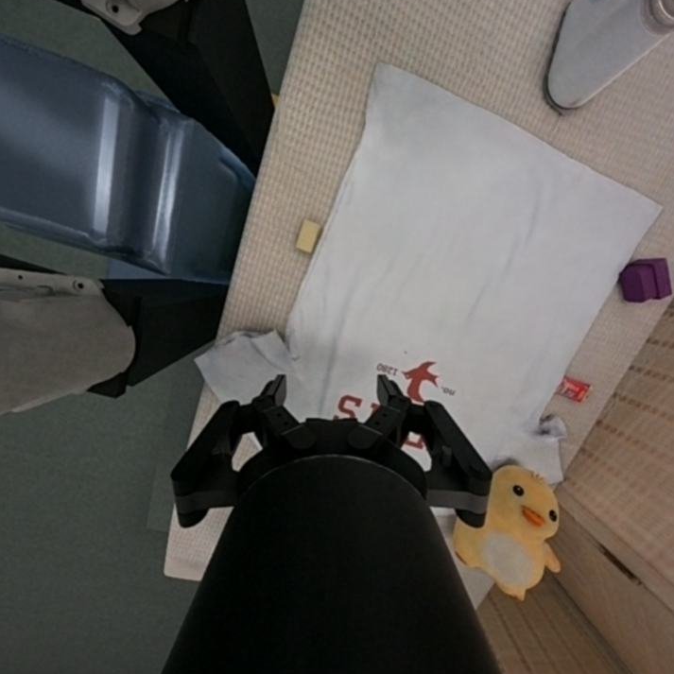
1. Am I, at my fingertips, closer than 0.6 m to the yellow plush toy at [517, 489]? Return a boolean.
True
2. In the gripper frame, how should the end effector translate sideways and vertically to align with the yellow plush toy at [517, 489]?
Right: 0.306 m, down: 0.250 m
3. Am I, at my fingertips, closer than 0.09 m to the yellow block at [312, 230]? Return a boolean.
False
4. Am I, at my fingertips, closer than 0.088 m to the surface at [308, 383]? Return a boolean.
False
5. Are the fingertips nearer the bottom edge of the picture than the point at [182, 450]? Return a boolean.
False
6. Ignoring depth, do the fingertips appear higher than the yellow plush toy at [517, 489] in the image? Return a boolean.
True
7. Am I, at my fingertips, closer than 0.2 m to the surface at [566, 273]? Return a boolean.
False
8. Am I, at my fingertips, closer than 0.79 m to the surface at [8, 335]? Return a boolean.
True
